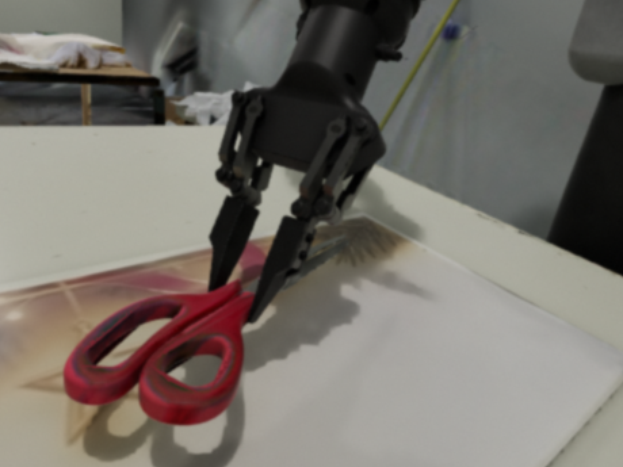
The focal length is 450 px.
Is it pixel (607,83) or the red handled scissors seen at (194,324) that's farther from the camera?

Pixel (607,83).

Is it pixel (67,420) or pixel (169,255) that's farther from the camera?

Pixel (169,255).

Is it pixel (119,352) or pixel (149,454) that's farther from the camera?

Pixel (119,352).

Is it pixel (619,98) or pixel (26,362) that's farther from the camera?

Pixel (619,98).

